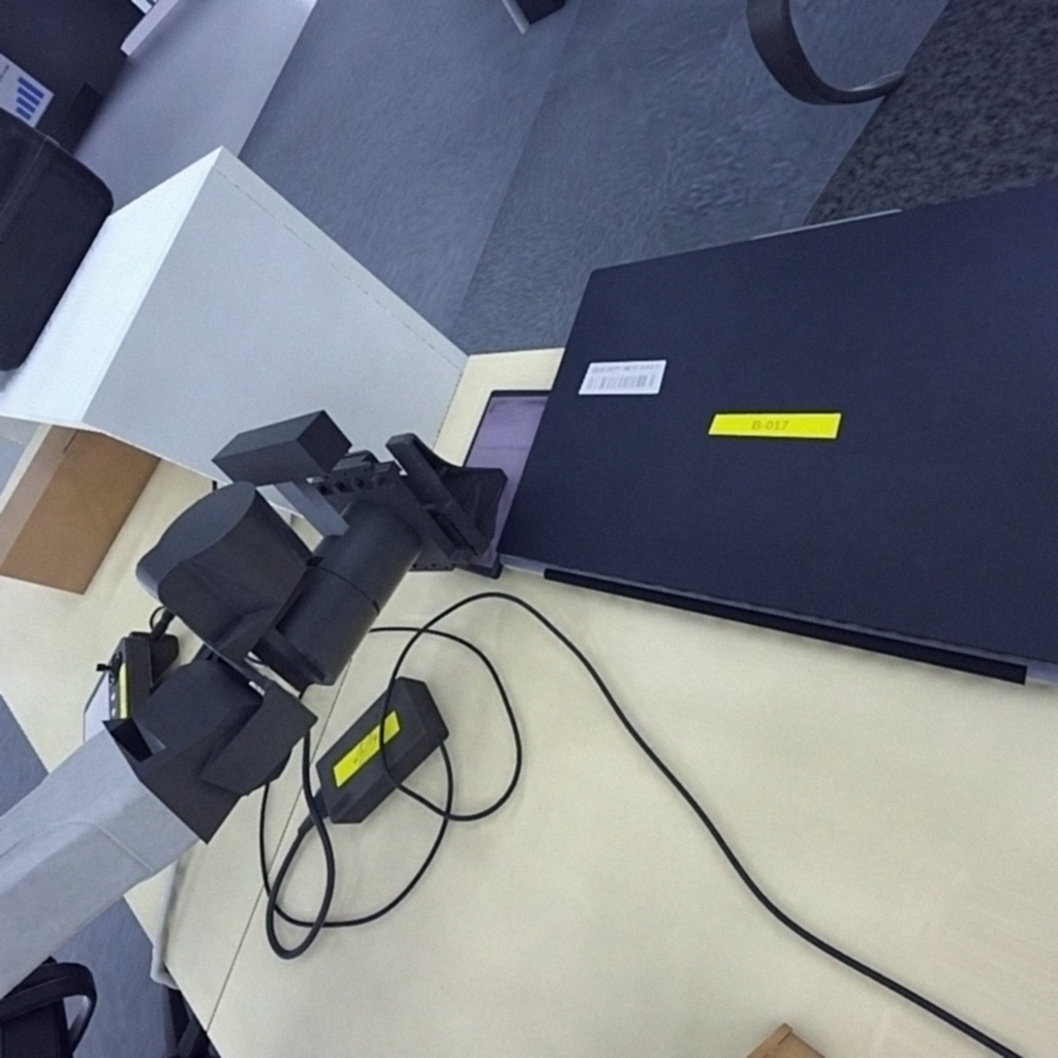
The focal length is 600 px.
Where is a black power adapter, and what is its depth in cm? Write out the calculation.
Position in the image: (348, 774)
Edges: (339, 736), (394, 789)
Span in pixels = sqrt((394 - 339)^2 + (789 - 736)^2) = 76 px
True span ≈ 5.8 cm
Distance from the camera = focal length * true span / span in pixels = 600 * 5.8 / 76 = 45.8 cm
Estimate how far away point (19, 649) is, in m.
1.053
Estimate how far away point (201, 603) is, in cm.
29.5
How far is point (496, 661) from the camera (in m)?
0.436
